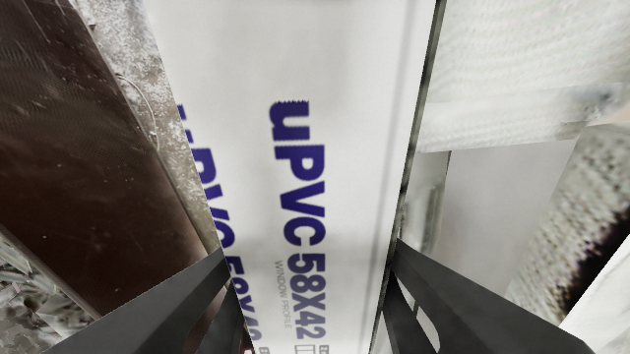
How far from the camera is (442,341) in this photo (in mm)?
52

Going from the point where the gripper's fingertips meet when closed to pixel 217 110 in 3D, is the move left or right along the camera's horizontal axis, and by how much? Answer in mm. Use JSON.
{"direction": "left", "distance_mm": 21}

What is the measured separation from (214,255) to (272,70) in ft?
0.217

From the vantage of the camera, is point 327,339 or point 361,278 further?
point 327,339

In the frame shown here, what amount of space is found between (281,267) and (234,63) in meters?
0.063

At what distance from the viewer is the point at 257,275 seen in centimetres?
7.7

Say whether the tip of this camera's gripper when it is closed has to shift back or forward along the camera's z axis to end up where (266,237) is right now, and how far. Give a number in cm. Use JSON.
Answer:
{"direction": "back", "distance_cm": 4.6}

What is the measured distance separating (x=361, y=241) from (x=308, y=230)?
0.059ft

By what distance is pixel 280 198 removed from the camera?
61mm

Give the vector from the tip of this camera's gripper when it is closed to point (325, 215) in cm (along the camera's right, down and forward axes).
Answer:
(0.4, -1.8, -4.9)

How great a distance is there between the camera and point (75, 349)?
0.134ft

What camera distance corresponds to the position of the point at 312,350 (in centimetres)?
10.3

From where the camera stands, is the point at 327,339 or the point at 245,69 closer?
the point at 245,69

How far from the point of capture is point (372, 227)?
6.7cm

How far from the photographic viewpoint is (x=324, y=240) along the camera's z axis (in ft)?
0.227

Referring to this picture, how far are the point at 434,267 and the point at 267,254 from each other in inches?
2.08

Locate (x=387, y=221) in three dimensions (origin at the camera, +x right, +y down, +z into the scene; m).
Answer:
(0.022, 0.014, 0.066)

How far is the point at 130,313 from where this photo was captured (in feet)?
0.164

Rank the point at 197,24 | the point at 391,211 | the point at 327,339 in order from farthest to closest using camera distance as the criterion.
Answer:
1. the point at 327,339
2. the point at 391,211
3. the point at 197,24

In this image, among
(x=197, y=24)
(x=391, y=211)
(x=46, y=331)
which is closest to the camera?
(x=197, y=24)

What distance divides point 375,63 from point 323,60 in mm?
11

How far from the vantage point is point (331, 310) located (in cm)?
8.8

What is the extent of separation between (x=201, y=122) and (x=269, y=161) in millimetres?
18

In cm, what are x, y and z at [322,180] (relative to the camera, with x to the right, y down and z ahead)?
(0.2, 0.1, 5.9)

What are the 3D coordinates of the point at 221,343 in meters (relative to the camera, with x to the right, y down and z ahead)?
(-0.035, 0.063, 0.081)

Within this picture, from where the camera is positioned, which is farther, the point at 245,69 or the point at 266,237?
the point at 266,237

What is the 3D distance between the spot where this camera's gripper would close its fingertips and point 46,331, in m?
1.673
